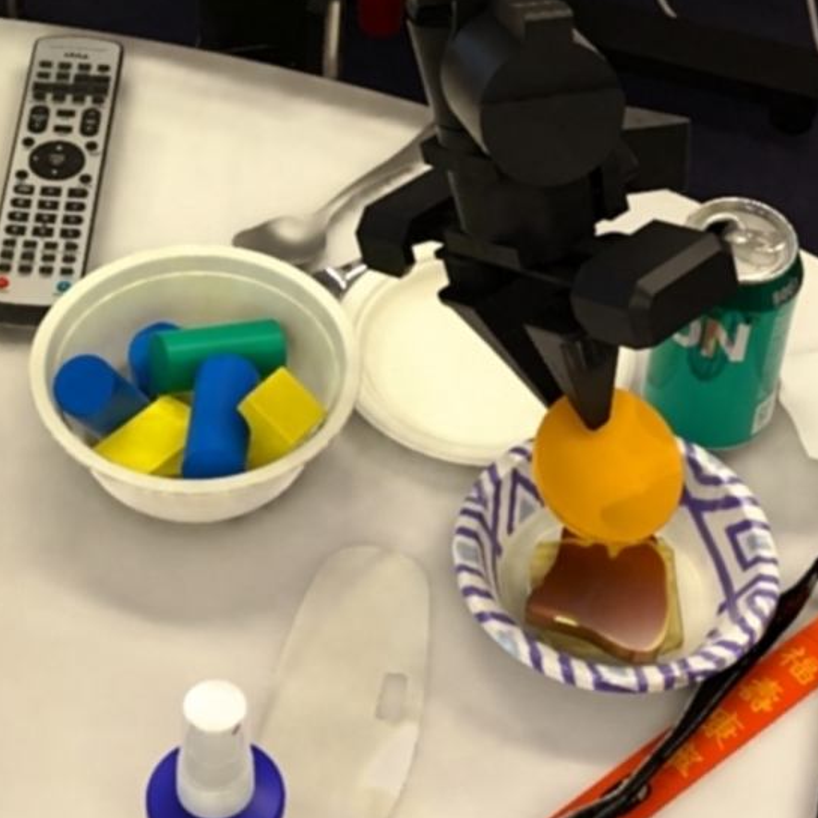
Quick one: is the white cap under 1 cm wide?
no
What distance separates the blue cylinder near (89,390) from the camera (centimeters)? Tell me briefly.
Roughly 110.1 cm from the viewpoint.
